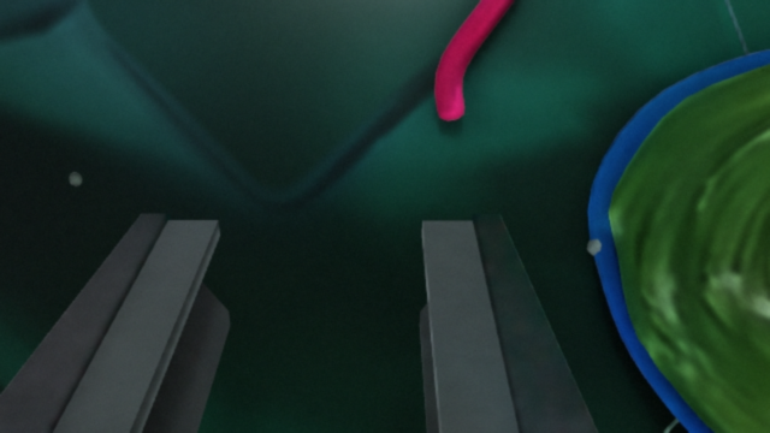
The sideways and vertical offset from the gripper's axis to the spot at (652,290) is 78 millimeters right and 44 millimeters down.
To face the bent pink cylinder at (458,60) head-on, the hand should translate 29 millimeters right and 7 millimeters up.
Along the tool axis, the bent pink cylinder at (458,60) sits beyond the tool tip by 94 millimeters.
